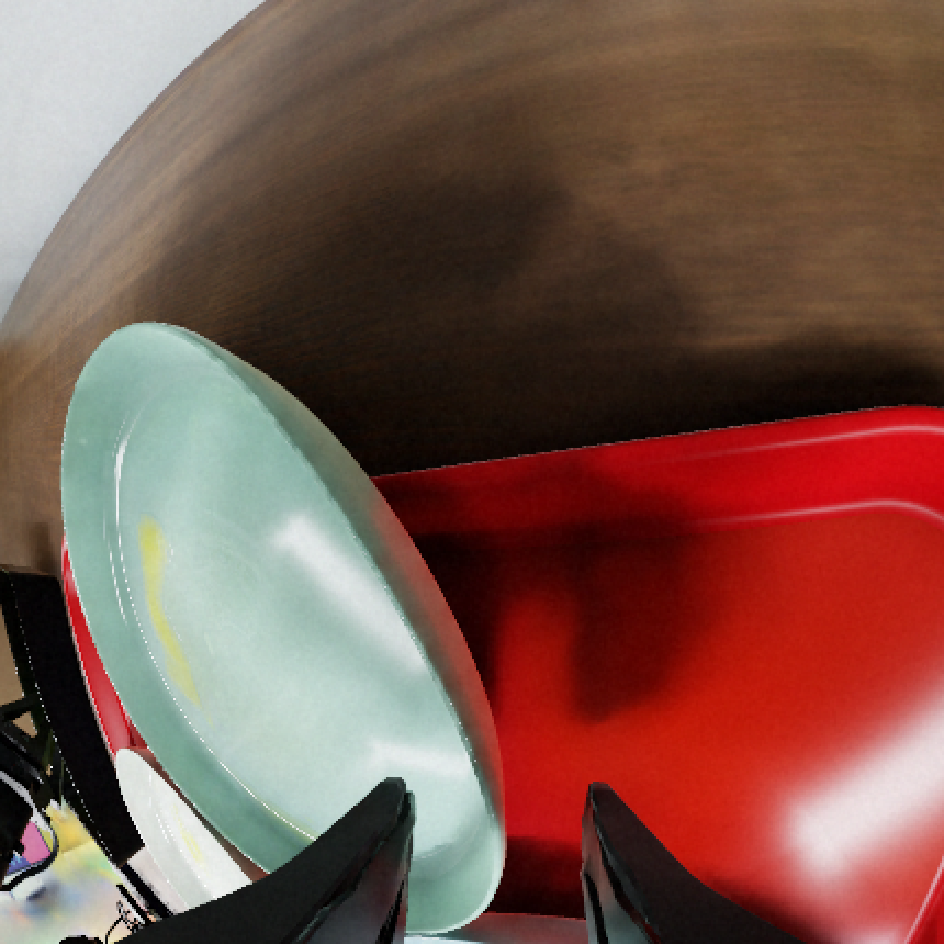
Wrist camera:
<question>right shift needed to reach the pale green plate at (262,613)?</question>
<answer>No</answer>
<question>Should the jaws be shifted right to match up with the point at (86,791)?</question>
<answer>No</answer>
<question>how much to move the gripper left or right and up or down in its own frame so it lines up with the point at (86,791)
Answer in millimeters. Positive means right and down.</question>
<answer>(-335, 213)</answer>
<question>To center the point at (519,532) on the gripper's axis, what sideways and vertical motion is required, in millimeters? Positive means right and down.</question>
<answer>(4, -43)</answer>
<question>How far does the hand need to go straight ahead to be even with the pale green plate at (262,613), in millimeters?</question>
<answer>38</answer>
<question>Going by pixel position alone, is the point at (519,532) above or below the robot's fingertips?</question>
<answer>Above</answer>
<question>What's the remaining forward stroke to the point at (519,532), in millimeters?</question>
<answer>31</answer>
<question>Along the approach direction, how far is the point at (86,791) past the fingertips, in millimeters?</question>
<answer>102</answer>
